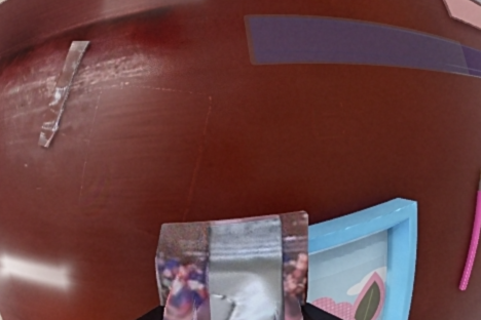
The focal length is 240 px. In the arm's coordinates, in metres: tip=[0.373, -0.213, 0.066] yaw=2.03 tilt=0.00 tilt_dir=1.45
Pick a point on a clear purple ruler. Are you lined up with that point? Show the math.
Clear purple ruler: pixel (379, 47)
Spot straight below the gripper: (229, 272)
Error right in the picture ≈ 0.095 m
Error up in the picture ≈ 0.129 m
Picture right, in the arm's axes = (cos(yaw), sin(yaw)) = (cos(2.03), sin(2.03)) = (-0.443, 0.896)
Picture up, in the arm's axes = (-sin(yaw), cos(yaw)) = (-0.896, -0.443)
Move = error right × picture right + error up × picture up = 0.095 × (-0.443, 0.896) + 0.129 × (-0.896, -0.443) = (-0.158, 0.028) m
Target = tip + move = (0.373, -0.213) + (-0.158, 0.028) = (0.215, -0.185) m
Distance to move = √((-0.158)² + 0.028²) = 0.160 m
Lined up (within 0.02 m)? 0.160 ≥ 0.02, so no
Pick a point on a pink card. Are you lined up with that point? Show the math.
Pink card: pixel (452, 3)
Spot straight below the gripper: (229, 272)
Error right in the picture ≈ 0.214 m
Error up in the picture ≈ 0.204 m
Picture right, in the arm's axes = (cos(yaw), sin(yaw)) = (cos(2.03), sin(2.03)) = (-0.443, 0.896)
Picture up, in the arm's axes = (-sin(yaw), cos(yaw)) = (-0.896, -0.443)
Move = error right × picture right + error up × picture up = 0.214 × (-0.443, 0.896) + 0.204 × (-0.896, -0.443) = (-0.278, 0.101) m
Target = tip + move = (0.373, -0.213) + (-0.278, 0.101) = (0.095, -0.112) m
Distance to move = √((-0.278)² + 0.101²) = 0.296 m
Lined up (within 0.02 m)? 0.296 ≥ 0.02, so no
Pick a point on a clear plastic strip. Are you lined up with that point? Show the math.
Clear plastic strip: pixel (73, 62)
Spot straight below the gripper: (229, 272)
Error right in the picture ≈ -0.095 m
Error up in the picture ≈ 0.117 m
Picture right, in the arm's axes = (cos(yaw), sin(yaw)) = (cos(2.03), sin(2.03)) = (-0.443, 0.896)
Picture up, in the arm's axes = (-sin(yaw), cos(yaw)) = (-0.896, -0.443)
Move = error right × picture right + error up × picture up = -0.095 × (-0.443, 0.896) + 0.117 × (-0.896, -0.443) = (-0.063, -0.137) m
Target = tip + move = (0.373, -0.213) + (-0.063, -0.137) = (0.310, -0.350) m
Distance to move = √((-0.063)² + (-0.137)²) = 0.151 m
Lined up (within 0.02 m)? 0.151 ≥ 0.02, so no
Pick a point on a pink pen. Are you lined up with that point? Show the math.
Pink pen: pixel (476, 222)
Spot straight below the gripper: (229, 272)
Error right in the picture ≈ 0.207 m
Error up in the picture ≈ 0.005 m
Picture right, in the arm's axes = (cos(yaw), sin(yaw)) = (cos(2.03), sin(2.03)) = (-0.443, 0.896)
Picture up, in the arm's axes = (-sin(yaw), cos(yaw)) = (-0.896, -0.443)
Move = error right × picture right + error up × picture up = 0.207 × (-0.443, 0.896) + 0.005 × (-0.896, -0.443) = (-0.096, 0.183) m
Target = tip + move = (0.373, -0.213) + (-0.096, 0.183) = (0.277, -0.030) m
Distance to move = √((-0.096)² + 0.183²) = 0.207 m
Lined up (within 0.02 m)? 0.207 ≥ 0.02, so no
